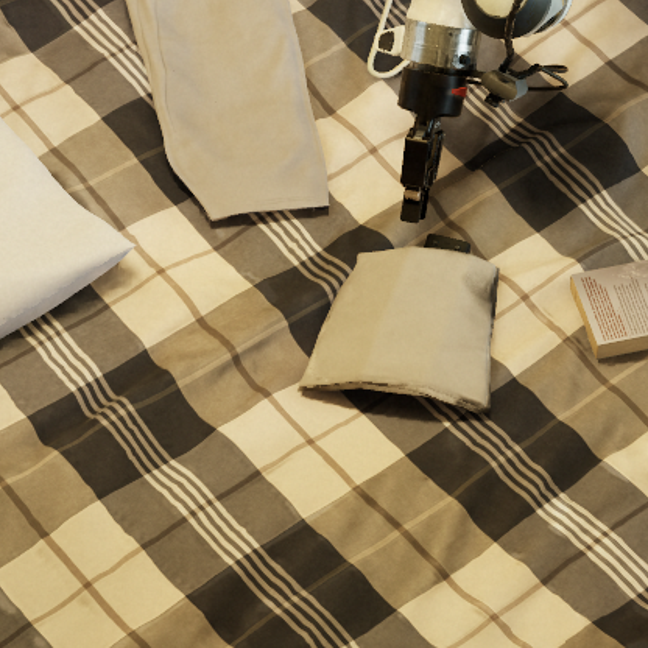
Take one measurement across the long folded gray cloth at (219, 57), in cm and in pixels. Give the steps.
True size ≈ 19.4 cm
Endpoints: (148, 75), (297, 38)
Apparent size = sqrt((297 - 148)^2 + (75 - 38)^2) = 154 px
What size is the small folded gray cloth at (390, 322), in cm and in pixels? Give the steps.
True size ≈ 18.7 cm
Endpoints: (327, 315), (491, 335)
Apparent size = sqrt((491 - 327)^2 + (335 - 315)^2) = 165 px
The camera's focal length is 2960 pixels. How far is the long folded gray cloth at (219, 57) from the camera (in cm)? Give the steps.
Depth = focal length * true size / apparent size = 2960 * 19.4 / 154 = 372.9 cm
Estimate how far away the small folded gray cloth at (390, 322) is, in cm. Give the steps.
Depth = focal length * true size / apparent size = 2960 * 18.7 / 165 = 335.5 cm
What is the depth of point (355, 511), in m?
3.186
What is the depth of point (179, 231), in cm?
344.1
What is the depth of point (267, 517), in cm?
317.1
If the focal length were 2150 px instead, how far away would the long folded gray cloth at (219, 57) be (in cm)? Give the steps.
Depth = focal length * true size / apparent size = 2150 * 19.4 / 154 = 270.8 cm
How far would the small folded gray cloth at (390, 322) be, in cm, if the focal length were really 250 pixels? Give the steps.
Depth = focal length * true size / apparent size = 250 * 18.7 / 165 = 28.3 cm
